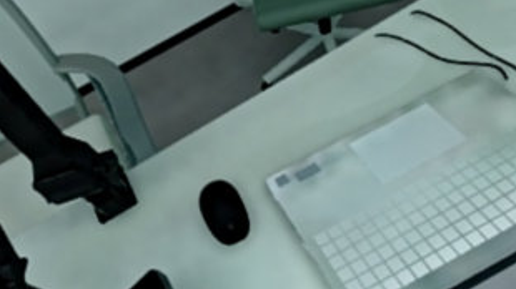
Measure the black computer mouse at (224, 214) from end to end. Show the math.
Actual size ≈ 9.6 cm
Opposite edges: (211, 181), (236, 243)
Apparent size = √((236 − 211)² + (243 − 181)²) = 67 px
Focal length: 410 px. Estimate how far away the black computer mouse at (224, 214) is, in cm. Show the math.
Depth = focal length × actual size ÷ apparent size = 410 × 9.6 ÷ 67 = 58.7 cm
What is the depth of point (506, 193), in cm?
49.1
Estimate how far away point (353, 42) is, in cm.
70.6
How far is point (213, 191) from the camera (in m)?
0.562
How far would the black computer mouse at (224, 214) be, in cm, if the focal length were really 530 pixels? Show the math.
Depth = focal length × actual size ÷ apparent size = 530 × 9.6 ÷ 67 = 75.9 cm
